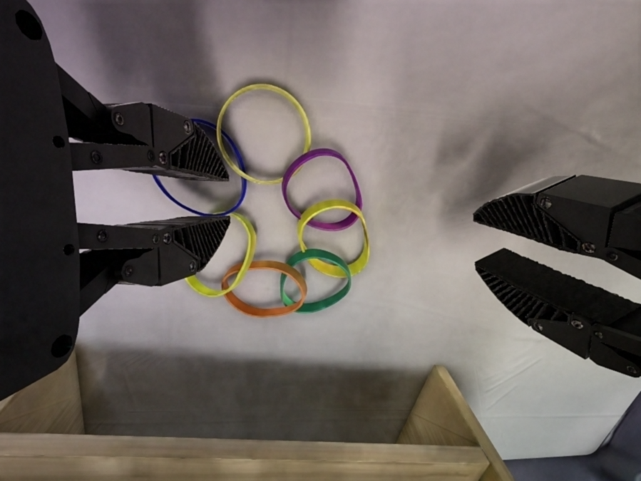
Find the depth of the yellow wristband at <198, 289>. Round it. roughly 25 cm
Can you tell how far the purple wristband at <287, 177> is from the camera? Round it. roughly 21 cm
what's the gap in depth from the blue wristband at <159, 185> to the green wristband at <320, 254>
Round it. roughly 5 cm
What distance separates the orange wristband at <258, 314> from the camera? Round it. roughly 27 cm
pixel <466, 302> vs pixel <609, 39>, which is further away pixel <466, 302>
which one closer to camera, pixel <455, 478> or pixel <188, 10>? pixel <188, 10>
